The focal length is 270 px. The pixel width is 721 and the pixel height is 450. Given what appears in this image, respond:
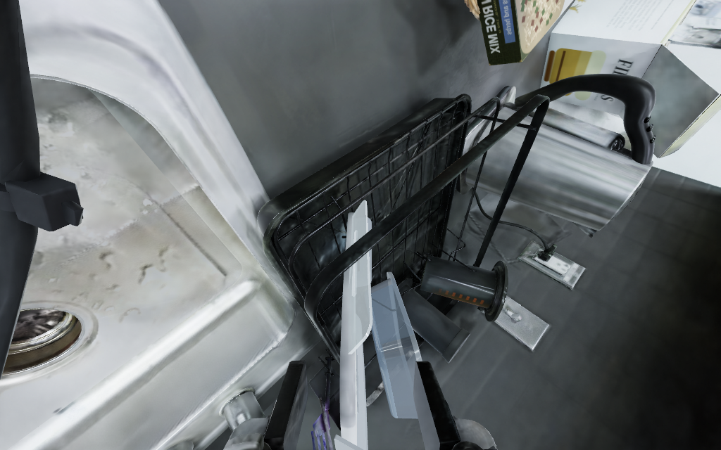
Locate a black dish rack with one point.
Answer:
[538, 102]

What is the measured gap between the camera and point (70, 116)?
8.78 inches

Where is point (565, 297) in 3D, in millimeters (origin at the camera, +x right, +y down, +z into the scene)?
(409, 144, 538)

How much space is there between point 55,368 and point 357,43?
0.505 metres

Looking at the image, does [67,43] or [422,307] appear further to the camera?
[422,307]

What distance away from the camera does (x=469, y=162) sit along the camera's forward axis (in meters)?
0.202

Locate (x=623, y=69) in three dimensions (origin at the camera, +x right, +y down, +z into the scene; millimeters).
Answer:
(452, -267, 462)

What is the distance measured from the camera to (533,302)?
1.767ft

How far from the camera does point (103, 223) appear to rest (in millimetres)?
281

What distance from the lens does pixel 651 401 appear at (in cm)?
42.0

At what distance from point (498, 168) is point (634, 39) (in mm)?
282

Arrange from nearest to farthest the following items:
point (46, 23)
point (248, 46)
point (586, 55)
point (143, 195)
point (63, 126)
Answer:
point (46, 23)
point (248, 46)
point (63, 126)
point (143, 195)
point (586, 55)

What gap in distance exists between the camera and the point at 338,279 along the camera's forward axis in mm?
381

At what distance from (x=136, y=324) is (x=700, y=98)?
2.754 feet

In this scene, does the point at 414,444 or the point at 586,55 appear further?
the point at 586,55

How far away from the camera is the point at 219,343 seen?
1.327 feet

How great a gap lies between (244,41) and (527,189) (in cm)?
43.2

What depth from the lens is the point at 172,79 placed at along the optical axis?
0.155 metres

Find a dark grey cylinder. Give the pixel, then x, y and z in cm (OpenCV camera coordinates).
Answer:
[475, 290], at (18.3, 10.4, 42.8)

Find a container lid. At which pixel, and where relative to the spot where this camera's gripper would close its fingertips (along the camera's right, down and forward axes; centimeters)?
[358, 314], offset (-0.1, -2.4, 1.0)
